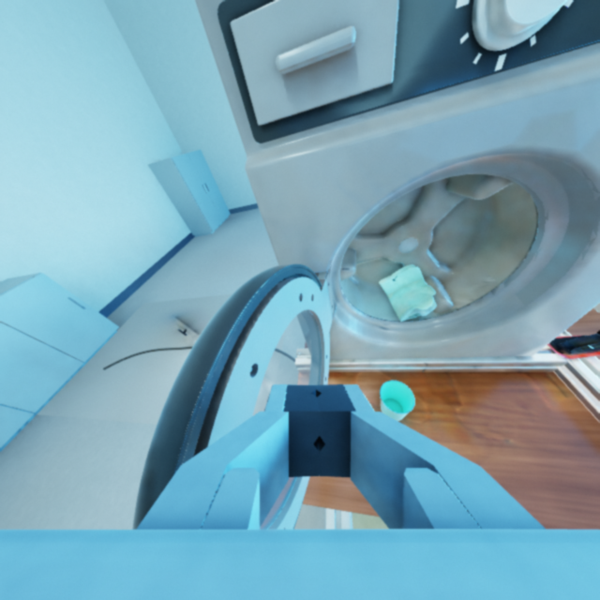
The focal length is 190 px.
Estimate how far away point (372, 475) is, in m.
0.042
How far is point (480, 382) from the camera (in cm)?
33.6
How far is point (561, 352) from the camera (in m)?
0.304
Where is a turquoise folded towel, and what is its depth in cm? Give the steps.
Pixel: (399, 289)
Opposite edges: (397, 270), (423, 315)
Apparent size = √((423 - 397)² + (315 - 270)²) = 52 px
True size ≈ 9.5 cm
Distance from the camera = focal length × true size / apparent size = 190 × 9.5 / 52 = 34.7 cm
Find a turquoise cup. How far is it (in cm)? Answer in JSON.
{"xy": [398, 393], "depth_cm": 32.4}
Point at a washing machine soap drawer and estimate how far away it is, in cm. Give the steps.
Pixel: (275, 54)
Opposite edges: (243, 69), (397, 27)
Apparent size = √((397 - 243)² + (69 - 27)²) = 160 px
True size ≈ 10.1 cm
Distance from the camera = focal length × true size / apparent size = 190 × 10.1 / 160 = 12.0 cm
